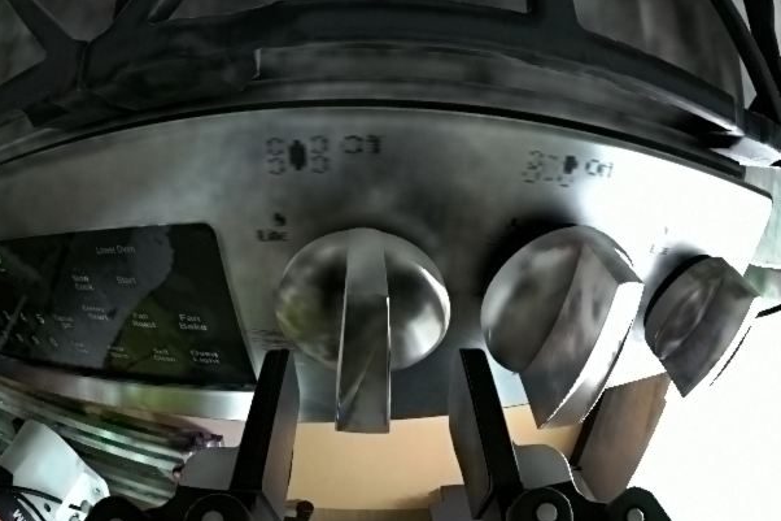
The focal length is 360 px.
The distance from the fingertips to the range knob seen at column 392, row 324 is 1.6cm.
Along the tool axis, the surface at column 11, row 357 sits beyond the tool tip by 3.6cm.
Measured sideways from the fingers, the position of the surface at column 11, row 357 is 24.1cm left.
